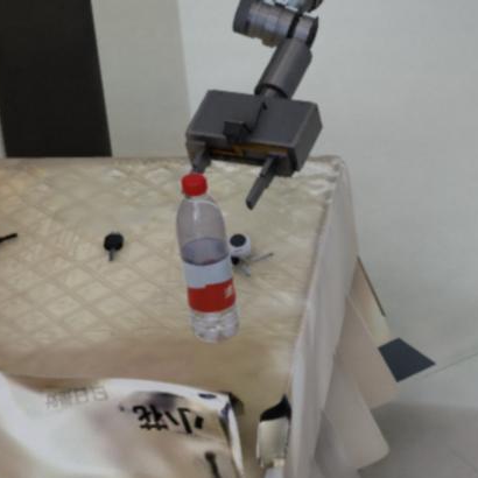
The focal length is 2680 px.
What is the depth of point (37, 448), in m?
3.013
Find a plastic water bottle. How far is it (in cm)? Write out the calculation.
Location: (204, 272)
Endpoints: (183, 269), (231, 262)
Size in pixels = sqrt((231 - 183)**2 + (269 - 262)**2) = 49 px
Real size ~ 6.1 cm
Distance = focal length * real size / size in pixels = 2680 * 6.1 / 49 = 333.6 cm
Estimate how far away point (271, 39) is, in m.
3.494
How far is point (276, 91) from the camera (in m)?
3.423
